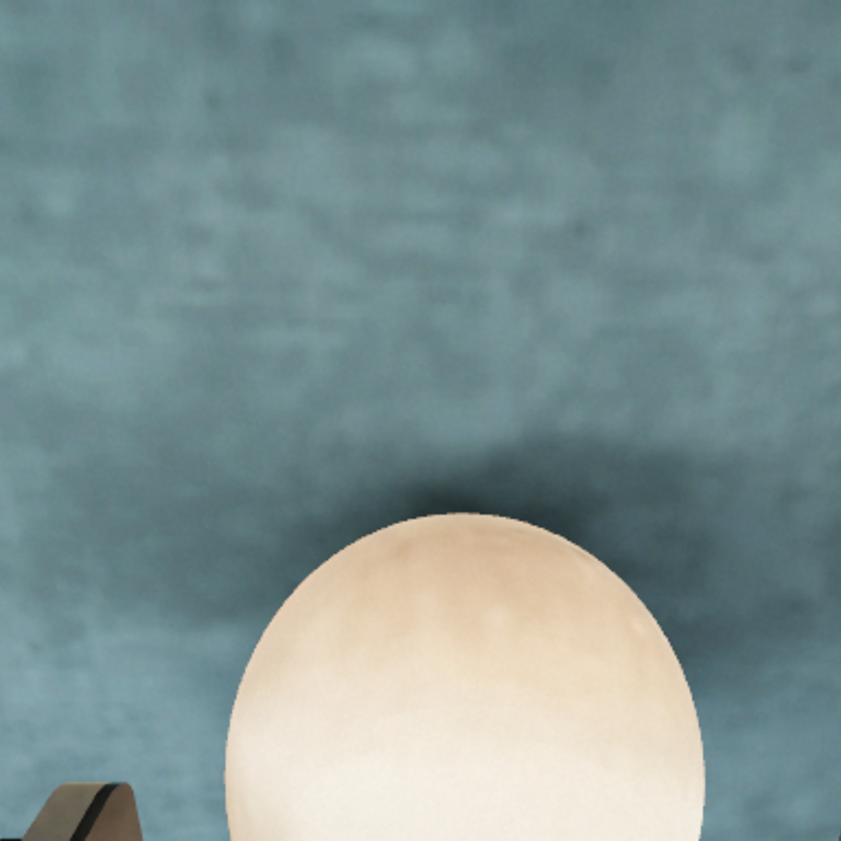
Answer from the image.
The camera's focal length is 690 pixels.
the surface at (500, 531) relative to the jaws, all three axes please
I need it in centimeters. Roughly is fine. right 0 cm, up 3 cm, forward 1 cm
Find the gripper displacement, left-right and up-down in the camera view, that aligns it with the surface at (454, 520). I need it in centimeters. Roughly is fine. left 0 cm, up 3 cm
Gripper needs to go left or right to reach the surface at (259, 653)? left
